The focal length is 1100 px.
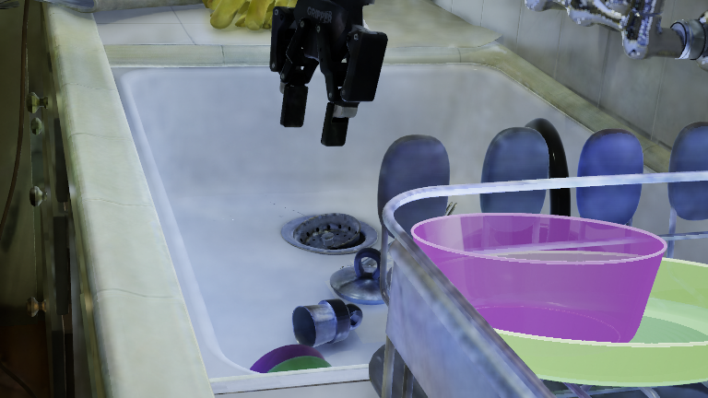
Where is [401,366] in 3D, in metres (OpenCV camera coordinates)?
(0.026, 0.092, 0.608)

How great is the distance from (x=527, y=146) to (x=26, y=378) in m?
1.920

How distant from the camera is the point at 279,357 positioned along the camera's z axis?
2.773 ft

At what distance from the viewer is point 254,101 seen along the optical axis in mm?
1335

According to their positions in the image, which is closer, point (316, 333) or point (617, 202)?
point (617, 202)

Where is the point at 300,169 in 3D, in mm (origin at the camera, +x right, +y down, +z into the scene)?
(-67, -36, 1375)

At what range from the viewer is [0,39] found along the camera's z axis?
2.271m

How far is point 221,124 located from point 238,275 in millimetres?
246

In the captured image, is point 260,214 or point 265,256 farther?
point 260,214

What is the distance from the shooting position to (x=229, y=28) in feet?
4.654

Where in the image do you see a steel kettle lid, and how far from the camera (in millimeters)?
(355, 278), 1125 millimeters

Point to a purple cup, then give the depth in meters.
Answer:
[285, 352], 0.849 meters

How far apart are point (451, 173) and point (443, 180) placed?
2.724ft

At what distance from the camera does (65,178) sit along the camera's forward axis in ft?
4.429

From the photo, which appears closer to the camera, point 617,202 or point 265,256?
point 617,202

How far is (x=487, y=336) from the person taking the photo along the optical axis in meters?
0.422

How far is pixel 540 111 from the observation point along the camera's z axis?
4.152 feet

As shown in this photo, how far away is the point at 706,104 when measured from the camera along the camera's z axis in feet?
3.322

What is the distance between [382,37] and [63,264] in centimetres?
65.9
